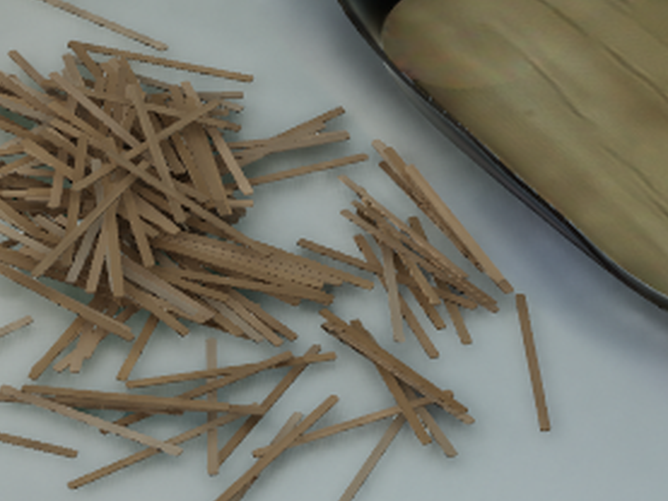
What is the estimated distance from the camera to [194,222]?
108.45 inches

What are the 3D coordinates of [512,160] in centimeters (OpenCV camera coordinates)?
(9.5, -4.8, 280.8)

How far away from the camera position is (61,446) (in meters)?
2.640

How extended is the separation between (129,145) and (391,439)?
274 mm

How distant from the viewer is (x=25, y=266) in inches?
107.44

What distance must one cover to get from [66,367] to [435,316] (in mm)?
191

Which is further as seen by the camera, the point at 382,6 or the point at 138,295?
the point at 382,6

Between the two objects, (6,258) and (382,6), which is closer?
(6,258)

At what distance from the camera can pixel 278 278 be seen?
272.8 centimetres

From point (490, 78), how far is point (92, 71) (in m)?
0.215

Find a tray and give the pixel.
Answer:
(620, 114)

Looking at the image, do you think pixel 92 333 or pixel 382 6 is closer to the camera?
pixel 92 333

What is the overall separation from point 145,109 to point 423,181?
15.5cm

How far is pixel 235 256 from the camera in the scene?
2738mm

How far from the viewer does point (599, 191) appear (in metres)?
2.785

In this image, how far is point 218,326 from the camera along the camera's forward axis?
2710 millimetres

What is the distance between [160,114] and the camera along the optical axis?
282.9cm

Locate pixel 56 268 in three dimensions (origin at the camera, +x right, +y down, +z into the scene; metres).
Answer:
(-0.143, 0.009, 2.730)
